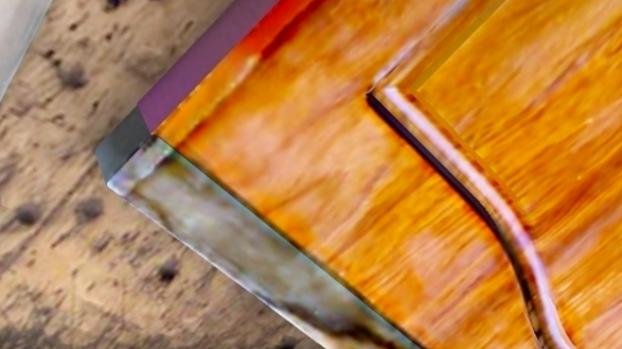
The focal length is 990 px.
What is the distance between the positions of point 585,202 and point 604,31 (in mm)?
72

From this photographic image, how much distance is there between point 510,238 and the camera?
40.1cm

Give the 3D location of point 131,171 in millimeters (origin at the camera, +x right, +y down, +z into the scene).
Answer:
(-60, -1, 333)

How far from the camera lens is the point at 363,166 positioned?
361 millimetres

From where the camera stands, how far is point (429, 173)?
0.371 m

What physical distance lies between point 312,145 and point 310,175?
0.012 m

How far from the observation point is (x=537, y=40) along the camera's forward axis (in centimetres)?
36.1

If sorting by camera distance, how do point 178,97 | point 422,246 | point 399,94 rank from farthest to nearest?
point 422,246 > point 399,94 > point 178,97

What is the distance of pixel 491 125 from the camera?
0.371 m

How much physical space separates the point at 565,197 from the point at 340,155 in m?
0.102

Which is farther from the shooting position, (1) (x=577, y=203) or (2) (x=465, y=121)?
(1) (x=577, y=203)

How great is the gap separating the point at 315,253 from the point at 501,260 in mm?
81

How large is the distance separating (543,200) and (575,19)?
7.4cm

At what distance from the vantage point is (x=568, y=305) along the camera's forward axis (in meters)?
0.422

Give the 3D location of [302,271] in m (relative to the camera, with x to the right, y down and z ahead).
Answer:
(-0.003, 0.036, 0.371)

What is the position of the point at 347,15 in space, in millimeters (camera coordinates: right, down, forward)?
(12, -53, 334)

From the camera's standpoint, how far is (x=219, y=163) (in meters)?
0.342

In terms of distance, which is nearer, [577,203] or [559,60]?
[559,60]

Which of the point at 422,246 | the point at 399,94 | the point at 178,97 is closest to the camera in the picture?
the point at 178,97

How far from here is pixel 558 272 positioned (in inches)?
16.22

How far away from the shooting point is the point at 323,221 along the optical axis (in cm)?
36.5

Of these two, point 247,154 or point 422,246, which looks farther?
point 422,246

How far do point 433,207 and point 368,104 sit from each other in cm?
5.3
